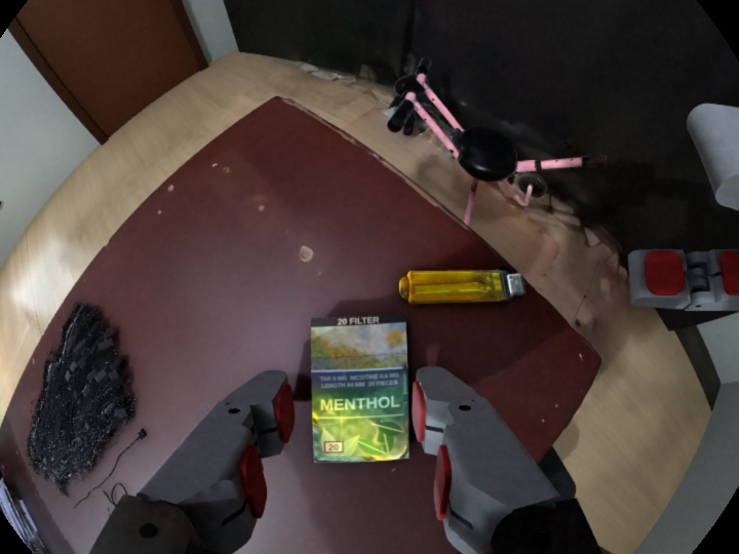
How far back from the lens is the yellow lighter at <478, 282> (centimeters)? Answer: 21.2 centimeters
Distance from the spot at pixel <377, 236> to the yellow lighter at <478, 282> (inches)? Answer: 3.4 inches
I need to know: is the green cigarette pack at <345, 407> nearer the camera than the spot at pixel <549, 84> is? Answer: Yes
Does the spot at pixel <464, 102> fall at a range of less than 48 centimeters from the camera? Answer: No
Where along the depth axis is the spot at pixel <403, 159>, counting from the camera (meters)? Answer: 1.206 meters
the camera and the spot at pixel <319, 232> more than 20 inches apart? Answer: No
